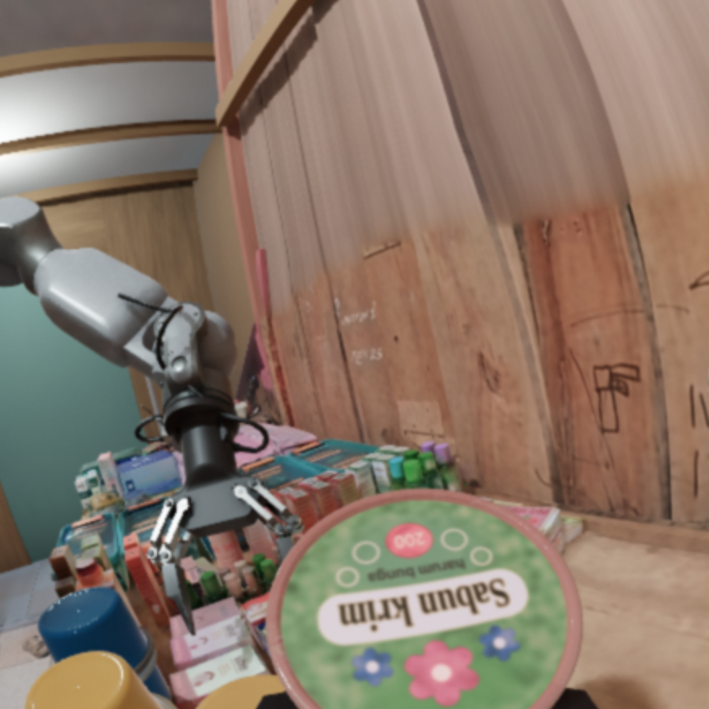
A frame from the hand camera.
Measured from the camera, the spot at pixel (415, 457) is sixty-three centimetres away.
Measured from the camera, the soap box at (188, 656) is thirty-three centimetres away.
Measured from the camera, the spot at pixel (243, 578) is forty-eight centimetres away.
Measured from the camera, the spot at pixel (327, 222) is ninety-nine centimetres away.
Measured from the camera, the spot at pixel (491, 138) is fifty-four centimetres away.
